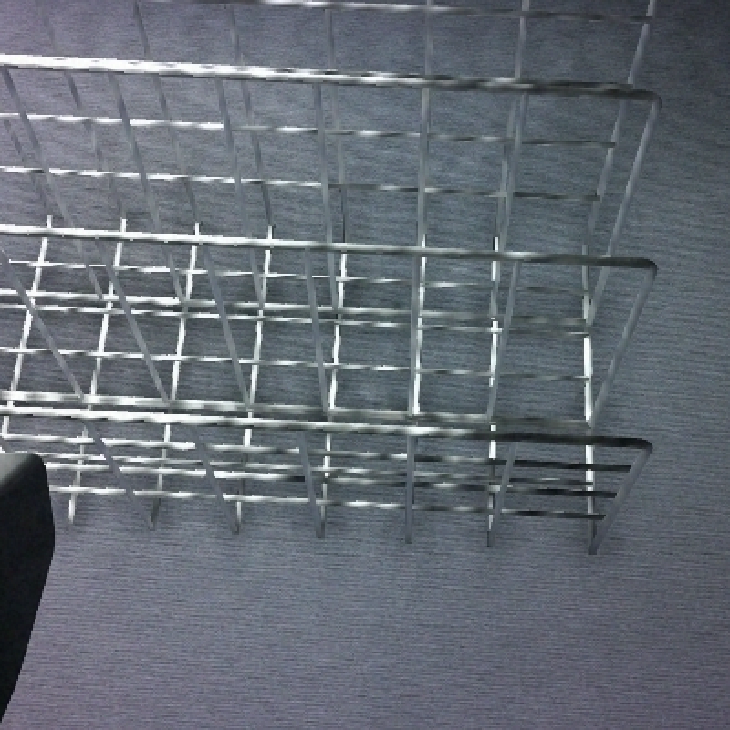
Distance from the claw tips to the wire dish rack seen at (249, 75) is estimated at 23 centimeters.
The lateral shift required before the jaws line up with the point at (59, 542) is 13 centimeters to the left.
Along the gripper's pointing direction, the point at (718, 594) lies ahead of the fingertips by 23 centimeters.
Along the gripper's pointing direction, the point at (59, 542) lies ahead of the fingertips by 24 centimeters.
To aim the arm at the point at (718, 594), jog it 9 centimeters to the right and 16 centimeters down.
